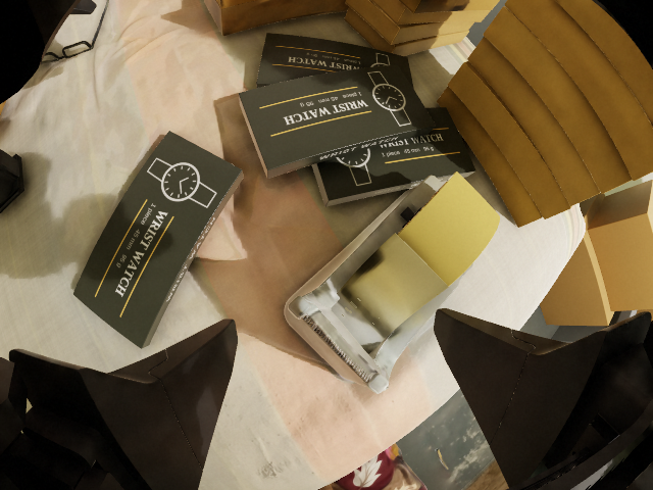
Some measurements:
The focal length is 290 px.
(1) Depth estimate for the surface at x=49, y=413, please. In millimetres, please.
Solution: Looks like 32 mm.
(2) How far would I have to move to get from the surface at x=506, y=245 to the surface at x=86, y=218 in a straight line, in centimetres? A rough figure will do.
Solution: Approximately 50 cm.
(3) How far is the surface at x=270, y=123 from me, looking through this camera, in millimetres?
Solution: It's roughly 256 mm from the lens.
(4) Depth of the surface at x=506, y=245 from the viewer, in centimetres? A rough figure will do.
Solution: Estimated at 32 cm.
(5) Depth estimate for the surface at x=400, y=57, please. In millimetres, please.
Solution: It's about 335 mm away.
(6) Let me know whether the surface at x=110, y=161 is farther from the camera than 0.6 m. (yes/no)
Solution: no
